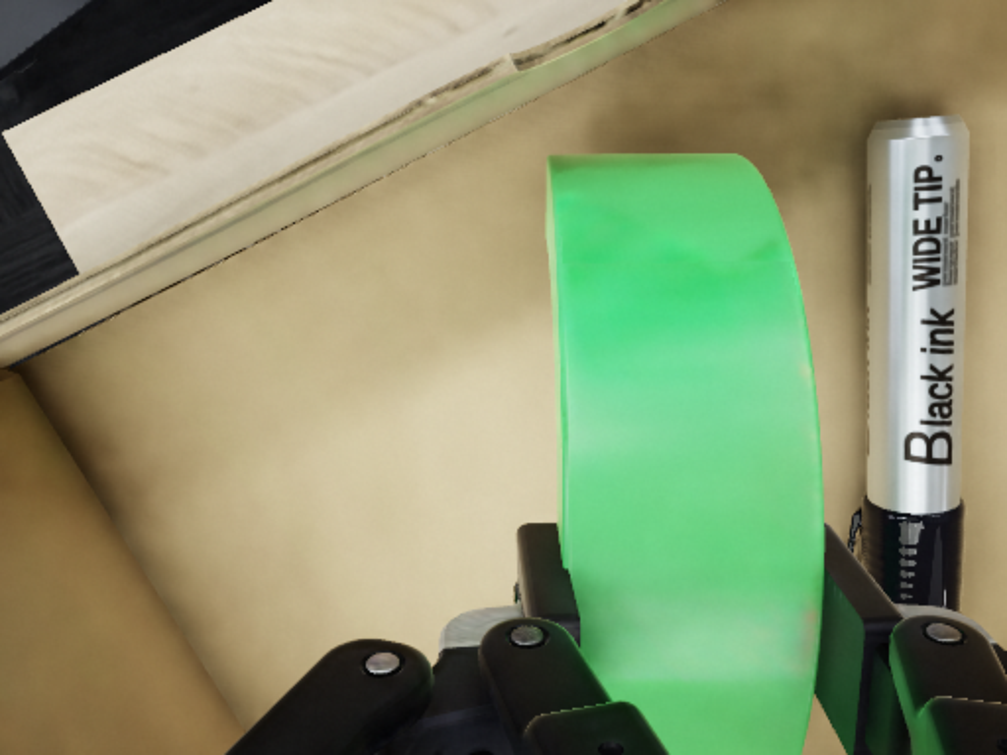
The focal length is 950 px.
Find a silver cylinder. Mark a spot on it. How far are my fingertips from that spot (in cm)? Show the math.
Where the fingertips would meet: at (667, 570), depth ≈ 16.9 cm
Silver cylinder: at (917, 451), depth ≈ 21.7 cm
Forward = object depth - fingertip depth = 21.7 - 16.9 = 4.8 cm
Right of the fingertips ≈ 6.6 cm
Down from the fingertips ≈ -1.8 cm
Total distance = √(forward² + right² + down²) = √(4.8² + 6.6² + (-1.8)²) = 8.4 cm
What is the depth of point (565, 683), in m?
0.111
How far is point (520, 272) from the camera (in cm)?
22.8
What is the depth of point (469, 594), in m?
0.249
